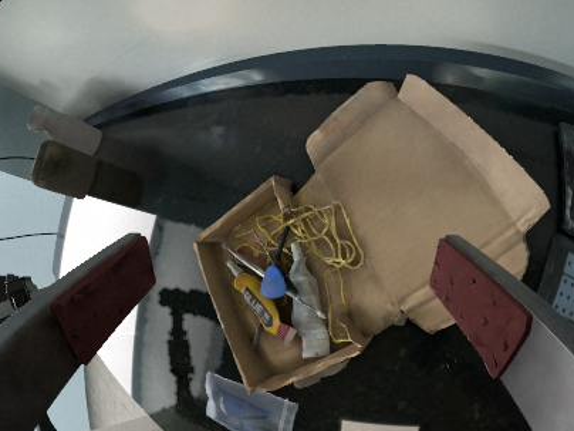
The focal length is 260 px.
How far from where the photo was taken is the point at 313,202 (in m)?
0.256

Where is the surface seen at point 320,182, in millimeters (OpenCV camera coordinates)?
(33, -33, 258)

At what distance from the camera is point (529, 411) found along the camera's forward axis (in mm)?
22

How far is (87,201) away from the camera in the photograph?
23.10 inches

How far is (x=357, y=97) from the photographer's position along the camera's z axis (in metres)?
0.223

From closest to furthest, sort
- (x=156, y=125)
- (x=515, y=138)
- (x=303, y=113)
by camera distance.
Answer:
1. (x=515, y=138)
2. (x=303, y=113)
3. (x=156, y=125)

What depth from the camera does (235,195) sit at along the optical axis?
12.37 inches

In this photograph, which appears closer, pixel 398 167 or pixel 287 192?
pixel 398 167

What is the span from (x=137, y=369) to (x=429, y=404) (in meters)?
0.443

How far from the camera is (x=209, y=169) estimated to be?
0.348 m

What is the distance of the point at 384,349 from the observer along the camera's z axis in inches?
7.80

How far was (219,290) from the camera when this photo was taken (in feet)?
0.883

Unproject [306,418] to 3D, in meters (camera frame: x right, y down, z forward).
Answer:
(0.016, 0.208, 0.211)

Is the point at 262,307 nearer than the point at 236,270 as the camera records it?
Yes

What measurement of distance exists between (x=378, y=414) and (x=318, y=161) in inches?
10.10

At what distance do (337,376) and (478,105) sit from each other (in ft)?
0.999

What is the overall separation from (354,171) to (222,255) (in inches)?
6.88
